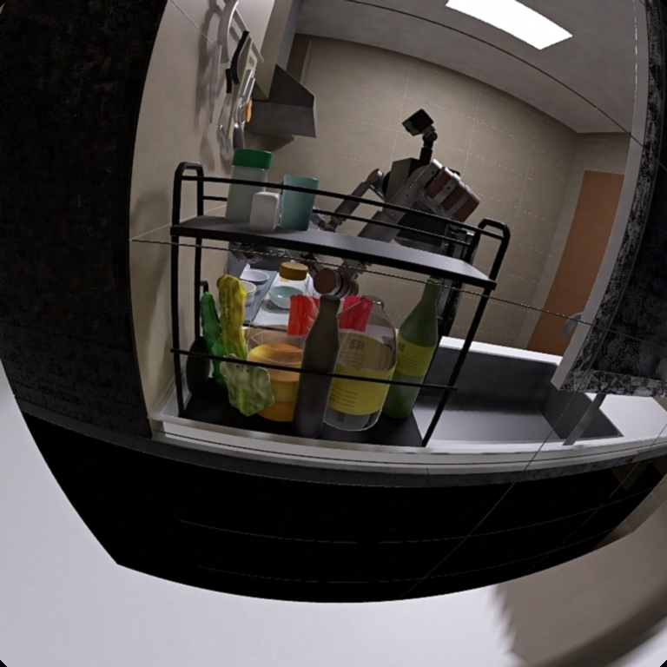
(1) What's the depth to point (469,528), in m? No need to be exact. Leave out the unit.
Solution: 0.64
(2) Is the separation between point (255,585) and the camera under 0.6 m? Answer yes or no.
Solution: No.
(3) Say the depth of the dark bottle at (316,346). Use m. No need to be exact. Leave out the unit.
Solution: 0.43
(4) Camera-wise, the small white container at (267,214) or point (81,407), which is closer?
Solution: small white container at (267,214)
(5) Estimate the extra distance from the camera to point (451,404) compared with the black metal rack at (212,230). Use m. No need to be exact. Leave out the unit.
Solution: 0.72
